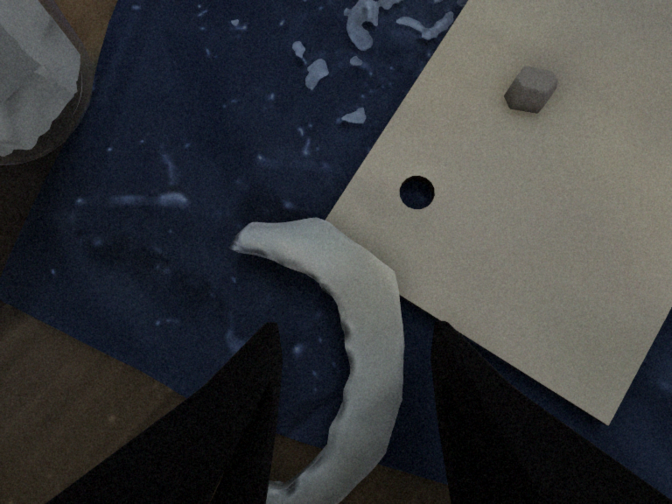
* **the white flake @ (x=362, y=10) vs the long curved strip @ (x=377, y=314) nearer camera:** the long curved strip
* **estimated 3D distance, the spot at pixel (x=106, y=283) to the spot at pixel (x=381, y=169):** 9.6 cm
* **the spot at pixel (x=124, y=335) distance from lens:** 13.9 cm
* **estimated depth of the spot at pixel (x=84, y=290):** 14.2 cm
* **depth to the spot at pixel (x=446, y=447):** 9.9 cm
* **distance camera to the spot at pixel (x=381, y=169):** 13.7 cm
